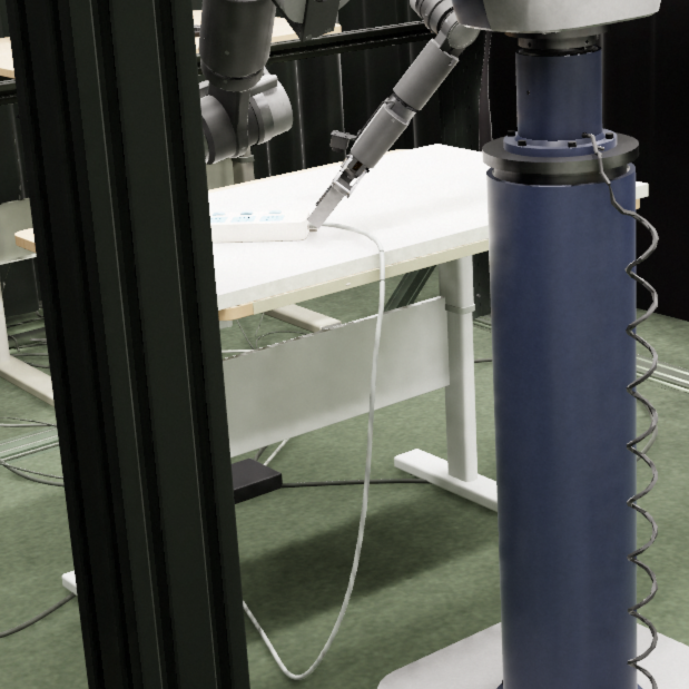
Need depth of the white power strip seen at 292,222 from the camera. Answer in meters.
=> 2.28 metres.
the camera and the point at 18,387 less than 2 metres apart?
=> No.
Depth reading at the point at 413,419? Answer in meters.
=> 3.37 metres.
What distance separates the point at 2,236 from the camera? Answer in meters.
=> 3.76 metres.
